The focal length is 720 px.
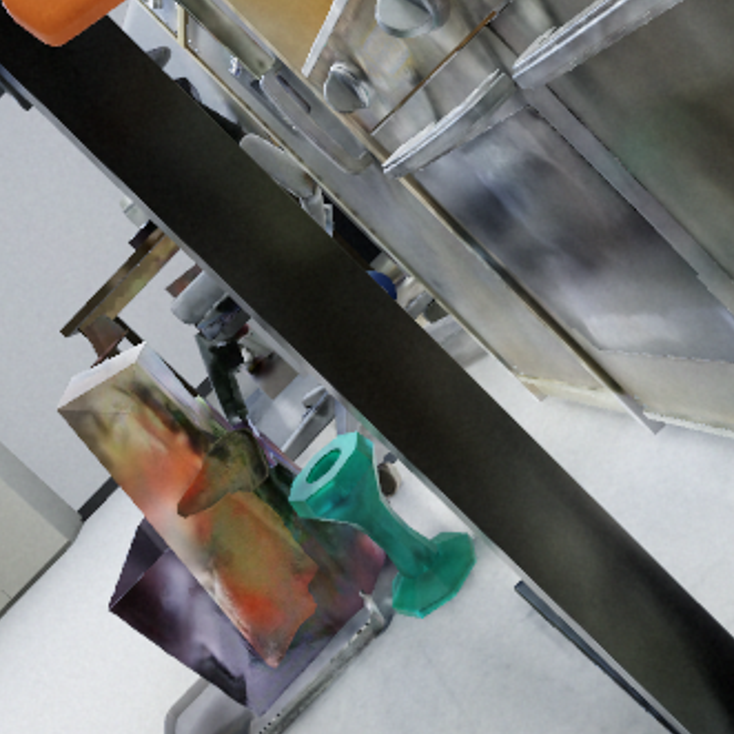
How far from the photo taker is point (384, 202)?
938 millimetres

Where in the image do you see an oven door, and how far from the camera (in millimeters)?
(659, 322), 688 millimeters

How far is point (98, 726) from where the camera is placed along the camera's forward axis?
1.48 metres

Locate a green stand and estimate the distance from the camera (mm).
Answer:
[437,562], 961 mm

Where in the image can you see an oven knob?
(406, 16)

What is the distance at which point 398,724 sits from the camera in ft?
2.69

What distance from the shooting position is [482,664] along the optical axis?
0.80 m

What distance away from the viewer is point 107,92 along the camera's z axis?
336 mm

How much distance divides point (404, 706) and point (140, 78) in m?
0.73

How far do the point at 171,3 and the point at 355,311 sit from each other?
0.71 metres

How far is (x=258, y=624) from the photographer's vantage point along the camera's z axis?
3.280ft

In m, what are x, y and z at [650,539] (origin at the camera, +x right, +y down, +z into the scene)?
(0.257, 0.167, 0.774)

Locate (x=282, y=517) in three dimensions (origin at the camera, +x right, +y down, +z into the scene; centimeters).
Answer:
(-13.3, 20.9, 100.3)

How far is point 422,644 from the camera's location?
35.46 inches

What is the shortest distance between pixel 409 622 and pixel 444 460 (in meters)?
0.62

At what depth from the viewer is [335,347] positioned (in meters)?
0.38
